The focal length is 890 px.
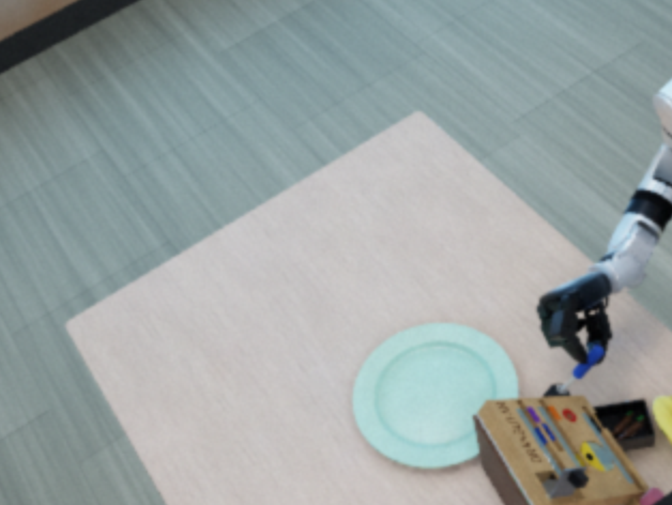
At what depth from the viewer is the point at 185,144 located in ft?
9.391

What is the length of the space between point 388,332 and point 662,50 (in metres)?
1.710

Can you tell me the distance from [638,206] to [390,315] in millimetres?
423

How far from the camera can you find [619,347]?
1300 mm

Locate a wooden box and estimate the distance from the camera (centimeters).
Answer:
(512, 446), 105.2 centimeters

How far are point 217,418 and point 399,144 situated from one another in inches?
24.50

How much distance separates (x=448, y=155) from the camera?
5.350 ft

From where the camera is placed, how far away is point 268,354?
1.435 metres

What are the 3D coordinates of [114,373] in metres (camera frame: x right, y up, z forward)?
(-0.363, -0.200, 1.478)

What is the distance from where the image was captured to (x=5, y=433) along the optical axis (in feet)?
7.551

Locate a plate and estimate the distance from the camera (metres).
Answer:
[431,362], 1.349 metres

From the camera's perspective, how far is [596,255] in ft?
7.386

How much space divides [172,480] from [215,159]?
1.594m

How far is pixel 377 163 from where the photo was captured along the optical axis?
1.655 m

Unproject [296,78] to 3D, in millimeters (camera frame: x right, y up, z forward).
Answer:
(-122, 552, 2952)

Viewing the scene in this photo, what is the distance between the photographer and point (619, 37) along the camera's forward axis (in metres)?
2.750
